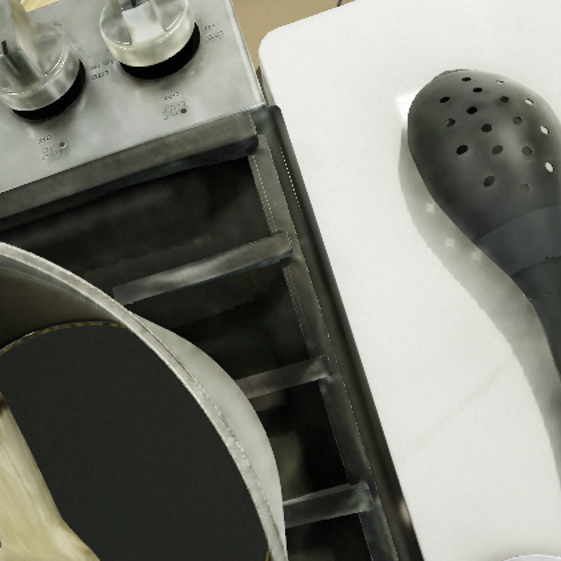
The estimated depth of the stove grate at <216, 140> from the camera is 9.5 inches.
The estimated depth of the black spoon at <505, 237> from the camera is 9.1 inches.
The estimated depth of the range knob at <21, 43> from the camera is 10.0 inches.
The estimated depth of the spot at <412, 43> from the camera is 11.0 inches.
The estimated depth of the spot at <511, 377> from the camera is 9.8 inches.
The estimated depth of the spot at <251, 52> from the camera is 50.7 inches.
